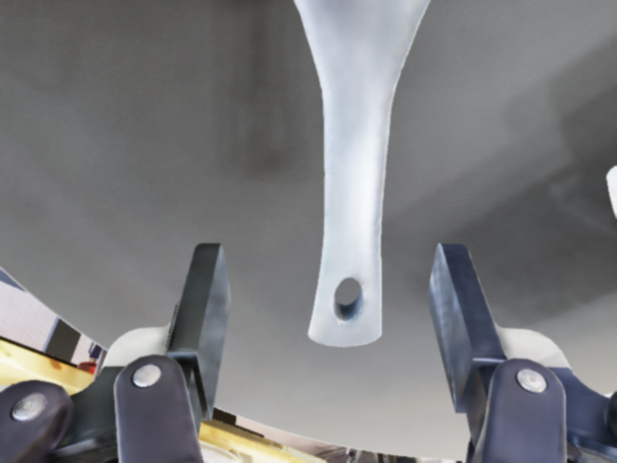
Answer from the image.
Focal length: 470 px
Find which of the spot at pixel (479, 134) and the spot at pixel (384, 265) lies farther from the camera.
spot at pixel (384, 265)
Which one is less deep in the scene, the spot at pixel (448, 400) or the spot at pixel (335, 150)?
spot at pixel (335, 150)
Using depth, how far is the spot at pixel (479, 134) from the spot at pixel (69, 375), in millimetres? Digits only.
527
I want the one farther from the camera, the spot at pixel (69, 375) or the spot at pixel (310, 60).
spot at pixel (69, 375)
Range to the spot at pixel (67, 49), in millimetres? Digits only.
218
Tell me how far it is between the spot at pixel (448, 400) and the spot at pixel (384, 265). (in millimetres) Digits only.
246
